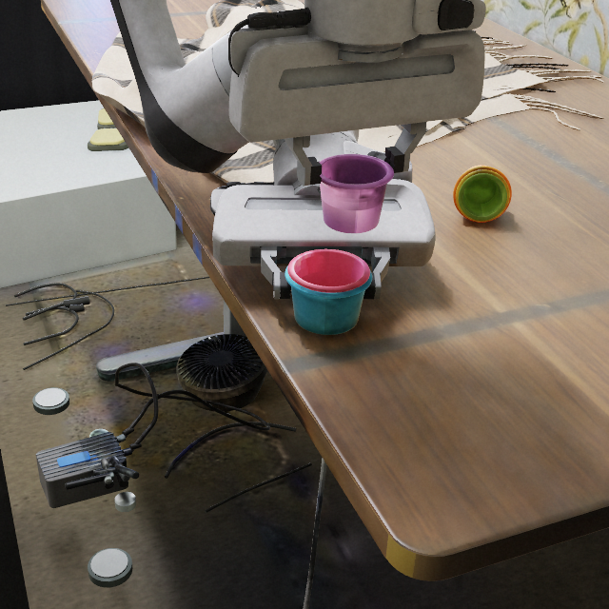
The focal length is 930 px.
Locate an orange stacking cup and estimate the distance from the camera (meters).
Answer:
(471,170), 0.972 meters

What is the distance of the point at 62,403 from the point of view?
61.62 inches

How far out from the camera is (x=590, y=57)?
1.459 meters

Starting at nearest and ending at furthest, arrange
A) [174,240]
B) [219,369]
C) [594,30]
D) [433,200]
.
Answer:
1. [433,200]
2. [594,30]
3. [219,369]
4. [174,240]

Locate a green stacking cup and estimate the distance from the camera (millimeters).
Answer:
[485,194], 1009 millimeters

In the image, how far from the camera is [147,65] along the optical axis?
0.912 meters

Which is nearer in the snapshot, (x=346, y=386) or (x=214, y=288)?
(x=346, y=386)

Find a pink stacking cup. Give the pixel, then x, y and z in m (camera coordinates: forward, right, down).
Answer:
[339, 279], at (0.832, 0.031, -0.023)

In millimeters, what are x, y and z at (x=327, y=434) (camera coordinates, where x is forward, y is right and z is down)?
(691, 17, 96)

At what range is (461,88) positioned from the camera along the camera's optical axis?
2.396 ft

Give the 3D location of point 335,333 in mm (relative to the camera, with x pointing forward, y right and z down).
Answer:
(801, 27, 25)

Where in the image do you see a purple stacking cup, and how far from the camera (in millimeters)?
[348, 208], 746 millimeters

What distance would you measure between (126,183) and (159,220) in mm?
159

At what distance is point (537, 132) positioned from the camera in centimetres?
121.9

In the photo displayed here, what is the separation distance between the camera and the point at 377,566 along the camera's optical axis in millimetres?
1719

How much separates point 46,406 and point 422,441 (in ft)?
3.321

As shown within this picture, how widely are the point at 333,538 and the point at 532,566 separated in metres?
0.373

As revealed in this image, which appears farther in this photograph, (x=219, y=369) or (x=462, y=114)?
(x=219, y=369)

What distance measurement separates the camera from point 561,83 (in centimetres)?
139.3

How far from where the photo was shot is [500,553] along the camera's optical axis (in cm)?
61.7

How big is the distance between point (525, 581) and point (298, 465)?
511 millimetres
